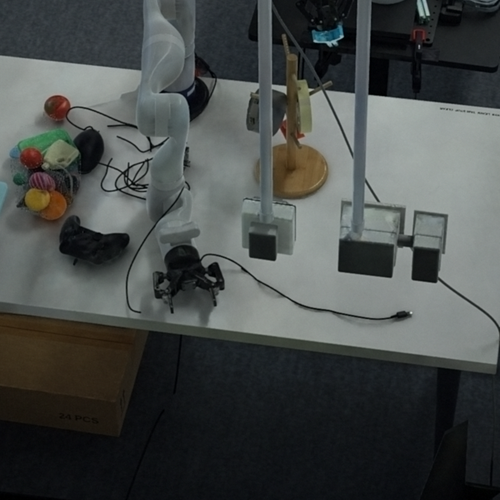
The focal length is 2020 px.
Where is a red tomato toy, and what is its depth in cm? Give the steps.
Position in the image: (56, 102)
Opposite edges: (50, 118), (62, 95)
Apparent span = sqrt((62 - 50)**2 + (118 - 95)**2) = 26 px
Real span ~ 5.9 cm
Distance from the camera = focal length * real span / apparent span = 2020 * 5.9 / 26 = 458.4 cm
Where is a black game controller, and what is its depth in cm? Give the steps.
Position in the image: (82, 246)
Opposite edges: (59, 235), (117, 255)
Apparent span = sqrt((117 - 59)**2 + (255 - 235)**2) = 61 px
Real span ~ 13.6 cm
Distance from the camera = focal length * real span / apparent span = 2020 * 13.6 / 61 = 450.4 cm
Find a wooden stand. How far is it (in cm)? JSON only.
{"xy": [294, 166], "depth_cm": 451.9}
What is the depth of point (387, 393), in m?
5.03
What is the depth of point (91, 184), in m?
4.54
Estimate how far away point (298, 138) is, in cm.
449.0
